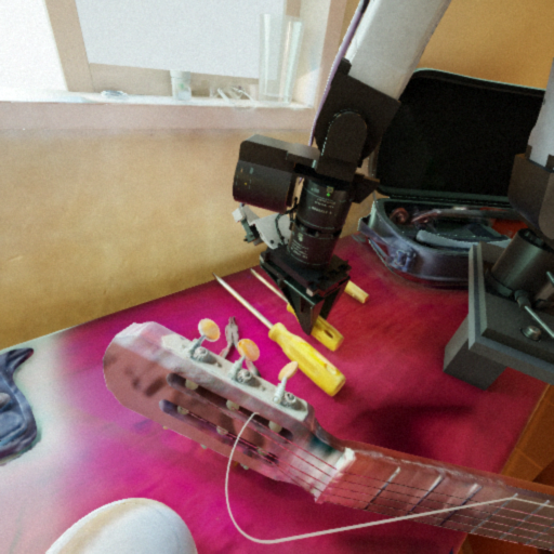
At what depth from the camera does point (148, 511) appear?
0.190 meters

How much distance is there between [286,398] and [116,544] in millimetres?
123

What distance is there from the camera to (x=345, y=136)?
9.58 inches

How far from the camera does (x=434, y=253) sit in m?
0.506

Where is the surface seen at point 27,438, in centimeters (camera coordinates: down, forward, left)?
(15.0, 27.1, 23.1)

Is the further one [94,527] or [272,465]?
[272,465]

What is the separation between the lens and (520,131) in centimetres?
68.1

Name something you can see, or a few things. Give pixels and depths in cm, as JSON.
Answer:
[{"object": "small jar", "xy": [181, 92], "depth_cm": 40.5}, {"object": "medium yellow screwdriver", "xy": [325, 335], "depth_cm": 38.9}, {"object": "large yellow screwdriver", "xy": [290, 341], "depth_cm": 37.6}, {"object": "guitar headstock", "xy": [214, 386], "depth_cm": 20.5}, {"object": "translucent glass", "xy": [279, 51], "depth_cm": 44.3}]

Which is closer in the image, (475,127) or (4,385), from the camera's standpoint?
(4,385)

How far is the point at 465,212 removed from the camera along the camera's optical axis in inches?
25.41

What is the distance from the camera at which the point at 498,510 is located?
0.223 m

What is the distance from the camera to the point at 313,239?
1.069 feet

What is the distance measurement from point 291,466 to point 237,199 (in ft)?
0.837

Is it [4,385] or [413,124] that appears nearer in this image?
[4,385]

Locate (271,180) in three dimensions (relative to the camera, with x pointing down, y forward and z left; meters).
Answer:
(-0.099, 0.300, 0.006)

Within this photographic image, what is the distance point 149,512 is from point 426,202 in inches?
30.02

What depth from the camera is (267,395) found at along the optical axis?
0.670 feet

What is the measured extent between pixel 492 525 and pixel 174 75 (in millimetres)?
583
